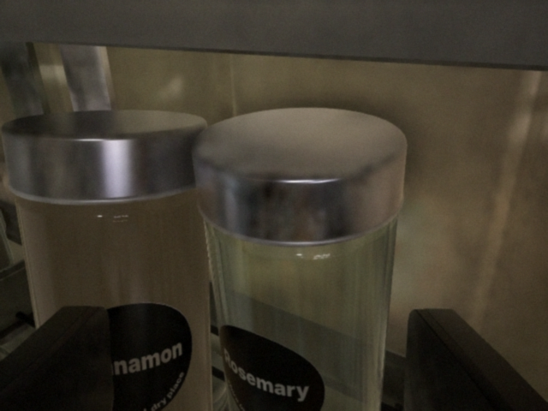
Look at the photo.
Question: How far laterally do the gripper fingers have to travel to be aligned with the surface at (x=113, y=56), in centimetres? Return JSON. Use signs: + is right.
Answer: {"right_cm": -5.5}

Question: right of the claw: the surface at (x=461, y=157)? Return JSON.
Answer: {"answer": true}

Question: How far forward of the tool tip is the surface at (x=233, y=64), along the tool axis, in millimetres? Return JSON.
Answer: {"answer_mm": 60}

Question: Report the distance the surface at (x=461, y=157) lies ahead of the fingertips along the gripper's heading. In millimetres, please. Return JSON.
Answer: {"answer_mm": 29}

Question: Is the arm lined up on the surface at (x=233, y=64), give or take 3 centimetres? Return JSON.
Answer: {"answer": false}

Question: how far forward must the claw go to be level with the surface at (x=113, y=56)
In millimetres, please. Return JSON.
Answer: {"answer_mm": 89}

